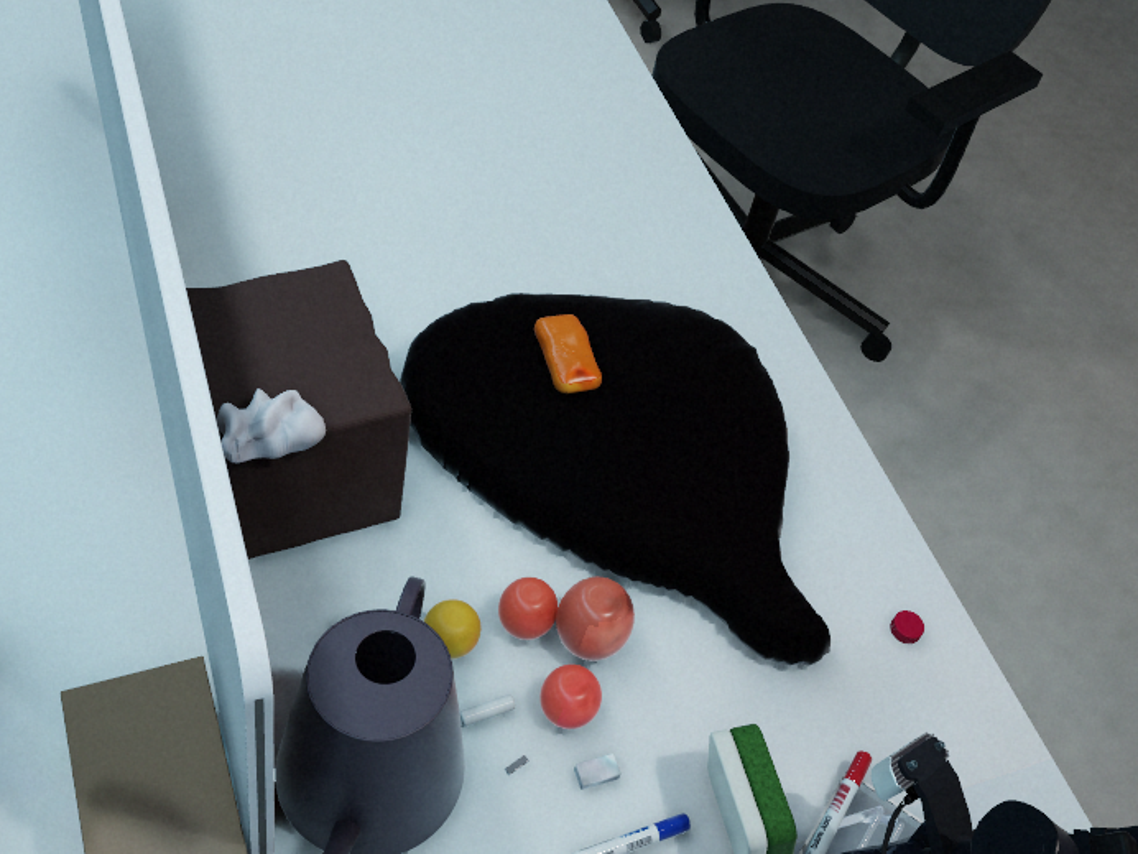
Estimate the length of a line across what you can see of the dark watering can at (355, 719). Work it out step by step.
Real span ≈ 13.2 cm
Endpoints: (286, 726), (458, 709)
Span in pixels = √((458 − 286)² + (726 − 709)²) = 173 px
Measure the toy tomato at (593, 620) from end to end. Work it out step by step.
Real span ≈ 7.3 cm
Endpoints: (566, 648), (624, 590)
Span in pixels = √((624 − 566)² + (648 − 590)²) = 82 px
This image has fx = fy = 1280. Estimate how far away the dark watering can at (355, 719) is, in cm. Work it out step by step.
Depth = focal length × real span ÷ span in pixels = 1280 × 13.2 ÷ 173 = 97.7 cm
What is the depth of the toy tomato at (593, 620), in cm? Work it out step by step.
Depth = focal length × real span ÷ span in pixels = 1280 × 7.3 ÷ 82 = 114.0 cm
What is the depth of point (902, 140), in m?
2.227
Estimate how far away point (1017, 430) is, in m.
2.502
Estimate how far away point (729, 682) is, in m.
1.181
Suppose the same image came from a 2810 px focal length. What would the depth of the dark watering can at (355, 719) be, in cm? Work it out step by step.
Depth = focal length × real span ÷ span in pixels = 2810 × 13.2 ÷ 173 = 214.4 cm
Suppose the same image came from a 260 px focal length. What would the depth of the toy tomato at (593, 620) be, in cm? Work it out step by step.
Depth = focal length × real span ÷ span in pixels = 260 × 7.3 ÷ 82 = 23.1 cm
